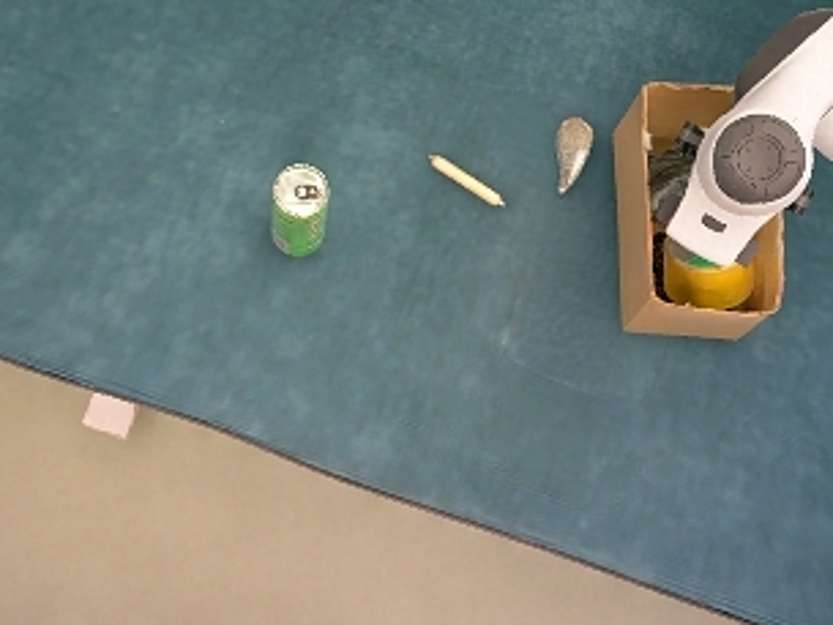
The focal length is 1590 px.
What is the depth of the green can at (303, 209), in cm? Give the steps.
Actual span ≈ 5.4 cm
Endpoints: (273, 208), (327, 211)
Span in pixels = √((327 - 273)² + (211 - 208)²) = 54 px
Depth = focal length · actual span / span in pixels = 1590 · 5.4 / 54 = 159.0 cm
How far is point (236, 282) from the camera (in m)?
1.706
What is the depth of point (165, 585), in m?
2.343
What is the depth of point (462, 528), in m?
2.384
